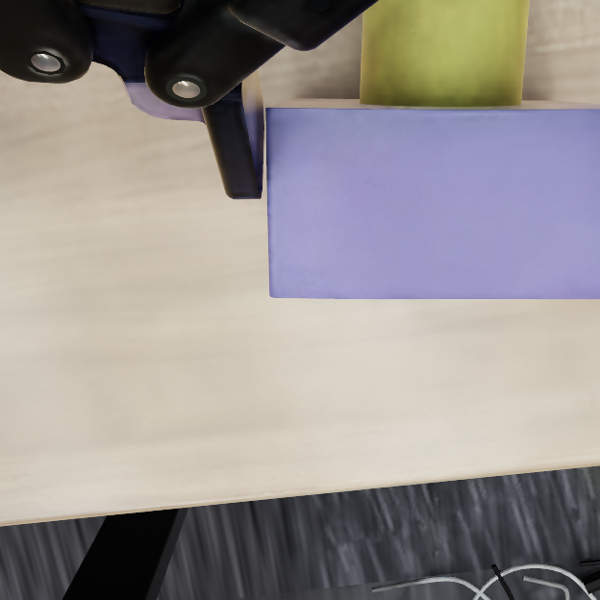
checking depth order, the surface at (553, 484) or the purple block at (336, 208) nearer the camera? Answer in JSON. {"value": "purple block at (336, 208)"}
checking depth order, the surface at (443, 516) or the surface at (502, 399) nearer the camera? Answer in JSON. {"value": "surface at (502, 399)"}
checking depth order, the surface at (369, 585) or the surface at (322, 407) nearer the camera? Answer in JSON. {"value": "surface at (322, 407)"}
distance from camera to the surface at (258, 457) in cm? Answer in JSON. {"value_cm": 24.5}
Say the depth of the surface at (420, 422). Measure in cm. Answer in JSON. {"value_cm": 23.9}
